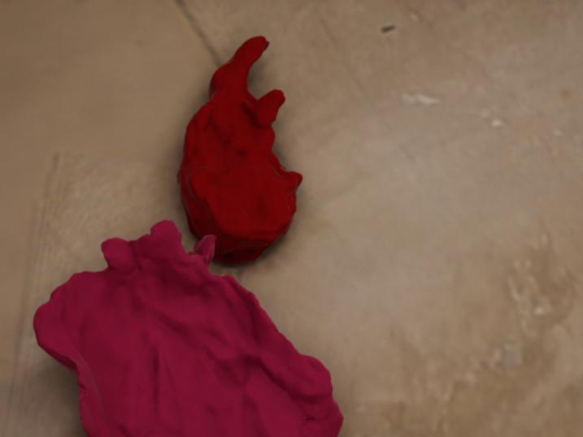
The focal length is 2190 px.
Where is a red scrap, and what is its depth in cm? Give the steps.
Location: (260, 208)
Edges: (215, 70), (256, 258)
Apparent size = sqrt((256 - 215)^2 + (258 - 70)^2) = 192 px
Real size: about 4.7 cm
Depth = focal length * real size / apparent size = 2190 * 4.7 / 192 = 53.6 cm
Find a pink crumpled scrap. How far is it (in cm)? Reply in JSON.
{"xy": [259, 436], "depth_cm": 45.8}
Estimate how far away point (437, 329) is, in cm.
49.8
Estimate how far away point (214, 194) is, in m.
0.494
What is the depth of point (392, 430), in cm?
48.5
